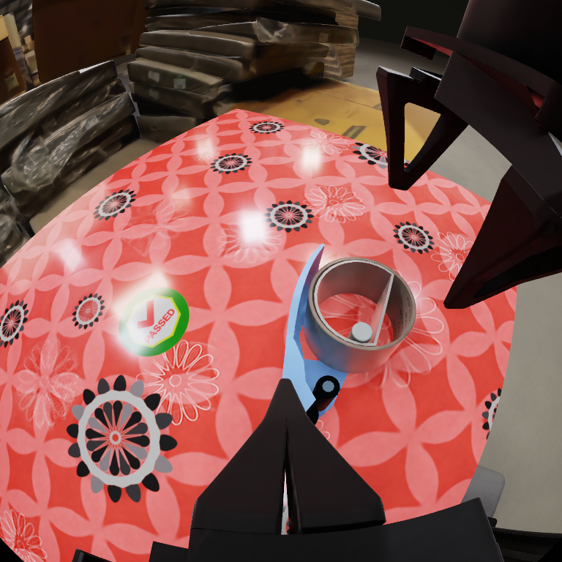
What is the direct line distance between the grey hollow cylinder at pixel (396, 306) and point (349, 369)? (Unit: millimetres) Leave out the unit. 68
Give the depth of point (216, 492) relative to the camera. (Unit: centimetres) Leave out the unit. 5.1
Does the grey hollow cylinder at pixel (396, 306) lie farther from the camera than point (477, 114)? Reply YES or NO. YES
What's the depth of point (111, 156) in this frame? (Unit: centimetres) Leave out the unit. 138.0
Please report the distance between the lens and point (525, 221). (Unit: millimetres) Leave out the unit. 50
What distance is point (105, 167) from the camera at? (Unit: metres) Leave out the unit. 1.295
